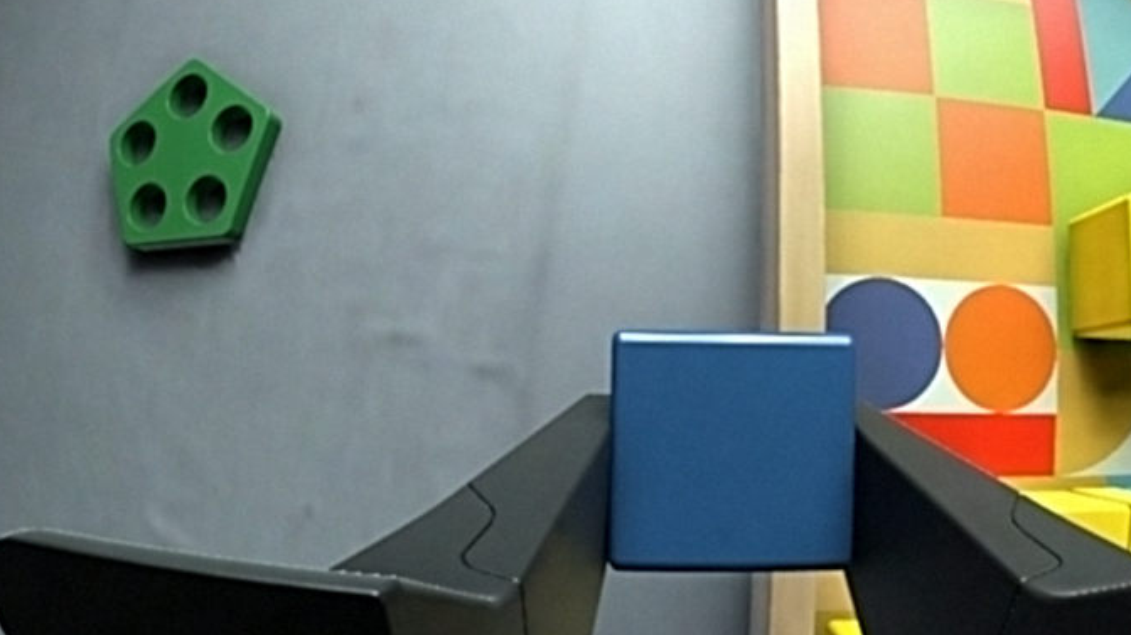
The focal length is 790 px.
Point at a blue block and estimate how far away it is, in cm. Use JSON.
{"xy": [774, 411], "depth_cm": 9.2}
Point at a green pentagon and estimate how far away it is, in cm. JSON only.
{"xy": [181, 154], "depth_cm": 17.4}
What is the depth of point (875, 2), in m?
0.18
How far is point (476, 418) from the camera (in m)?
0.18
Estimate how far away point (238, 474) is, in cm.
17.9
